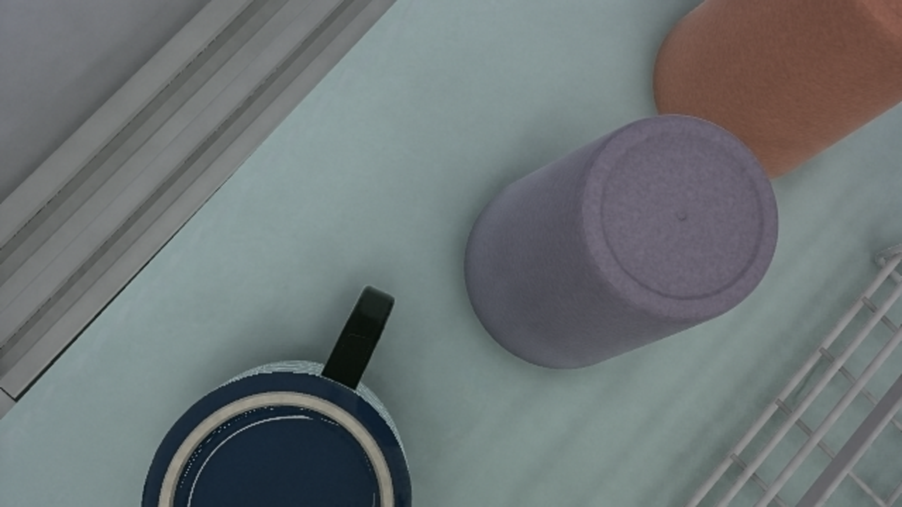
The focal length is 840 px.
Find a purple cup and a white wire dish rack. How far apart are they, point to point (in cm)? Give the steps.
Purple cup: pixel (618, 210), depth ≈ 23.9 cm
White wire dish rack: pixel (881, 420), depth ≈ 25.4 cm
Gap across the image ≈ 10.3 cm
Depth gap = 25.4 - 23.9 = 1.5 cm
Distance = √(gap across the image² + depth gap²) = √(10.3² + 1.5²) = 10.4 cm
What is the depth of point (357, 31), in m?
0.384
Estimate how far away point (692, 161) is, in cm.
24.4
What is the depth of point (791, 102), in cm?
31.0
